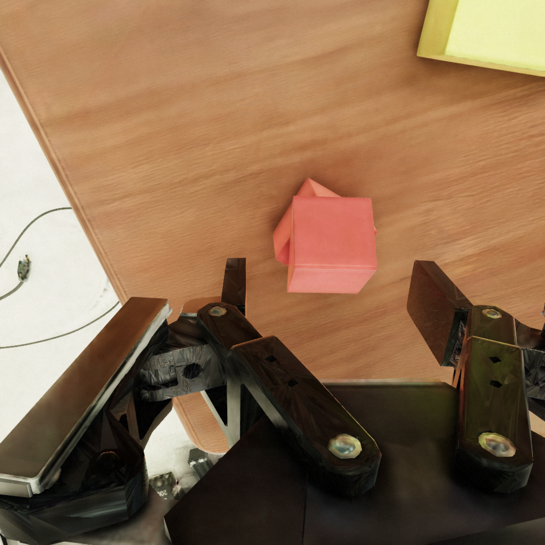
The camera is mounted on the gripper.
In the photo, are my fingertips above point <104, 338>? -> yes
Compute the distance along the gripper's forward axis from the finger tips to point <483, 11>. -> 5 millimetres
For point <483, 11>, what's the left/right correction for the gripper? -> right by 46 millimetres
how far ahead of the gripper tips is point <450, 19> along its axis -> 8 millimetres
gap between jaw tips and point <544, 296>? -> 124 millimetres
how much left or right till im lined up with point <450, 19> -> right by 37 millimetres
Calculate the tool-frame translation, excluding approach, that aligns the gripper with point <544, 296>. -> right by 115 millimetres, then down by 30 millimetres
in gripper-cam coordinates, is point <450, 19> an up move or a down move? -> up
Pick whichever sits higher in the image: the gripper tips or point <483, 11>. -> point <483, 11>
